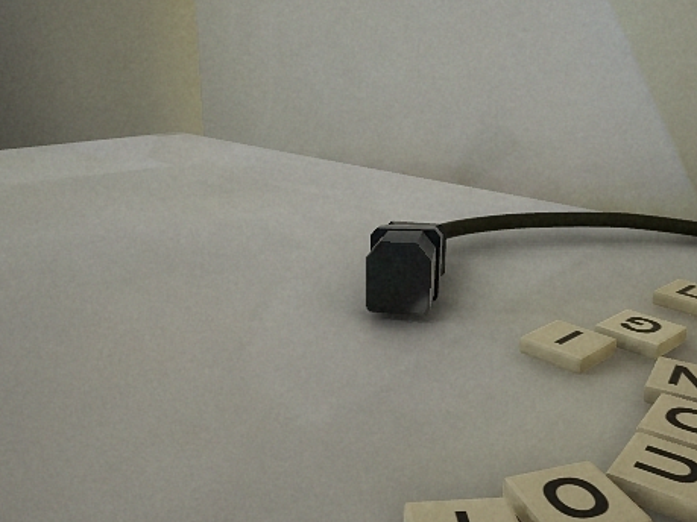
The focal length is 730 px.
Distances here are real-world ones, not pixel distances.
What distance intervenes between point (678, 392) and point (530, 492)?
5.4 centimetres

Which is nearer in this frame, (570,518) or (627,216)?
(570,518)

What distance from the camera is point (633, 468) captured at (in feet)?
0.414

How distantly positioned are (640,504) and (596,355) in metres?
0.056

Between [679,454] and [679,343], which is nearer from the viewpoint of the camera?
[679,454]

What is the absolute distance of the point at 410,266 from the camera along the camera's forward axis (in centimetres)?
19.7

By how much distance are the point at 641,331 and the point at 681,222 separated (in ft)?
0.377

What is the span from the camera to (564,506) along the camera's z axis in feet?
0.382

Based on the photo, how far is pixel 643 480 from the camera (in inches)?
4.83

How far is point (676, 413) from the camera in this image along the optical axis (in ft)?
0.471

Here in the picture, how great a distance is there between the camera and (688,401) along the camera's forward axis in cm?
14.8

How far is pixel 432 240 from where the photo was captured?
21.2 cm

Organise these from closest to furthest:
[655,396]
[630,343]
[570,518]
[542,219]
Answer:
[570,518] < [655,396] < [630,343] < [542,219]

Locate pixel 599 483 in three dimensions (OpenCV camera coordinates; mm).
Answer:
(43, 38, 122)

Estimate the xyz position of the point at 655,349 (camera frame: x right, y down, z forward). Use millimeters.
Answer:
(77, 22, 178)

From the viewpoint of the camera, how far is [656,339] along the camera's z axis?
0.180 m

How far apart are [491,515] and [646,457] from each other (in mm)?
35
